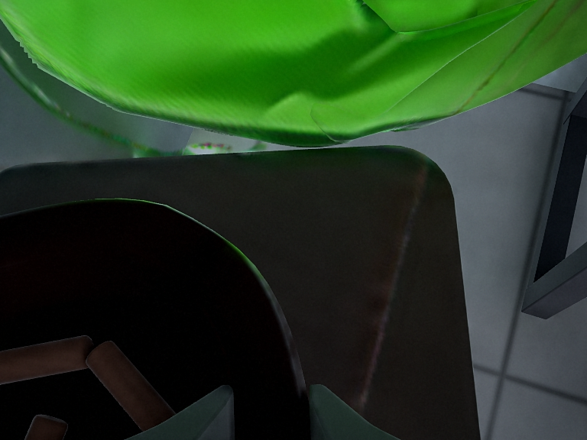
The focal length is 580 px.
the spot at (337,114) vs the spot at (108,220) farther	The spot at (337,114)
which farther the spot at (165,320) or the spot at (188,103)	The spot at (188,103)
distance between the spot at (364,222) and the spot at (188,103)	123 mm
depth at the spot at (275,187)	345 mm
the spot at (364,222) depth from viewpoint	334 mm
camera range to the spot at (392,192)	338 mm
